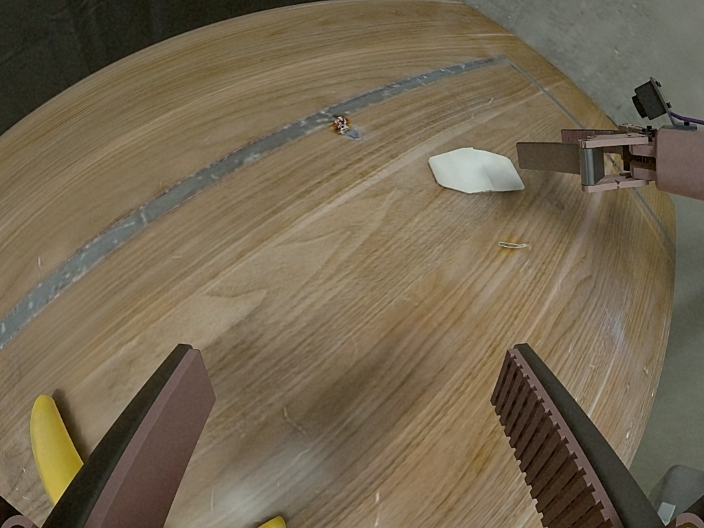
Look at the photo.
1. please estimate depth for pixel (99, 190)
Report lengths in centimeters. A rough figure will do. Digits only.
19
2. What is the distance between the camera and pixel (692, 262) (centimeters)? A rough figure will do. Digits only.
45
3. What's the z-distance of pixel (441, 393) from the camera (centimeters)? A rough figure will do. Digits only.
19
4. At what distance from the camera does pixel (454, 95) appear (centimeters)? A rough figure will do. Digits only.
33
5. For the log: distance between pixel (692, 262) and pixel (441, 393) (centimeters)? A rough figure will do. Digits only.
84
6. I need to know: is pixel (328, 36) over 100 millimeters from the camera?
yep
